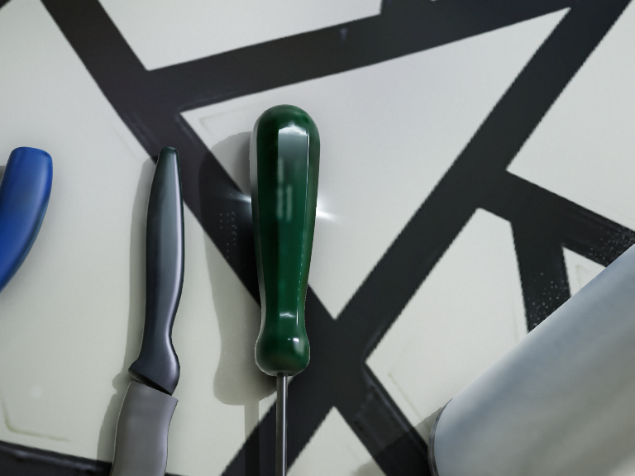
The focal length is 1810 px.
Operator: distance between the surface at [239, 26] and the black handled utensil seen at [159, 378]? Reply in plain English.
Robot: My estimate is 138 millimetres.
Operator: Estimate the distance from the camera to the surface at [465, 210]. Reply in plain English.
Robot: Somewhere near 645 millimetres.
Operator: Relative to the camera, is the surface at [551, 102] farther off than the surface at [18, 404]? Yes or no?
Robot: yes
Operator: Give the 3D distance separating the green screwdriver seen at [285, 146] and the surface at [465, 210]. Reply in plain English.
Robot: It comes to 75 millimetres.
Operator: Need depth of the surface at [239, 26] from the camera. Reply in plain English.
Robot: Depth: 648 millimetres.
Operator: For this image, determine the depth of the black handled utensil seen at [159, 378]. Reply in plain English.
Robot: Maybe 585 millimetres.
Operator: Distance of the green screwdriver seen at [285, 146] from the lens? Reply in plain English.
Robot: Maybe 609 millimetres.
Operator: So how far away from us is the surface at [245, 422] in this picture? Reply in plain English.
Robot: Looks like 595 millimetres.
